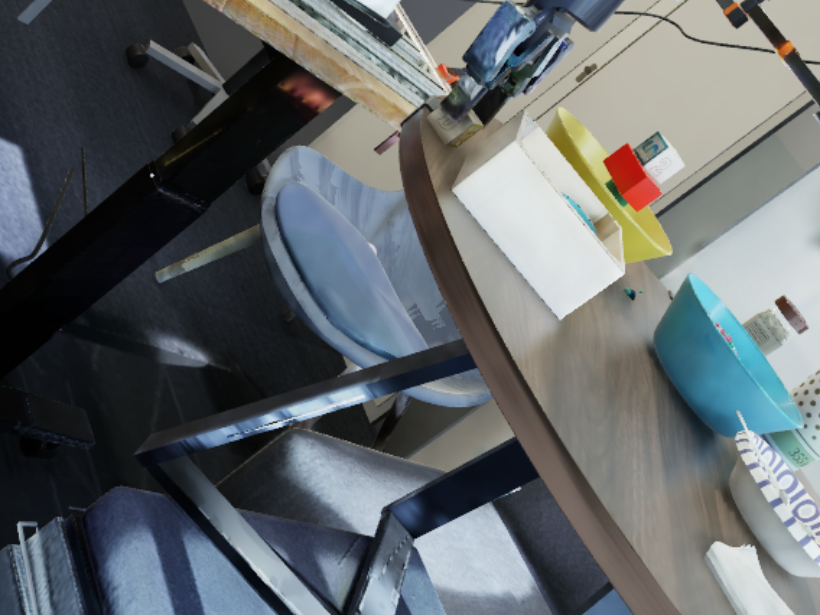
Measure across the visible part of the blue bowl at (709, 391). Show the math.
Physical size ≈ 14.4 cm
Edge pixels: (669, 304), (766, 432)
Size in the image = √((766 - 669)² + (432 - 304)²) = 161 px
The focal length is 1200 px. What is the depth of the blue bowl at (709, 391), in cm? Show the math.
Distance = focal length × physical size / size in the image = 1200 × 14.4 / 161 = 107.3 cm
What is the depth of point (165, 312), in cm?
268.4
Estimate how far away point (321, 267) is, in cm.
248.0
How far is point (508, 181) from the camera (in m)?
0.891
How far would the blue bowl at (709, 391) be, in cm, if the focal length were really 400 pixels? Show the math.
Distance = focal length × physical size / size in the image = 400 × 14.4 / 161 = 35.8 cm
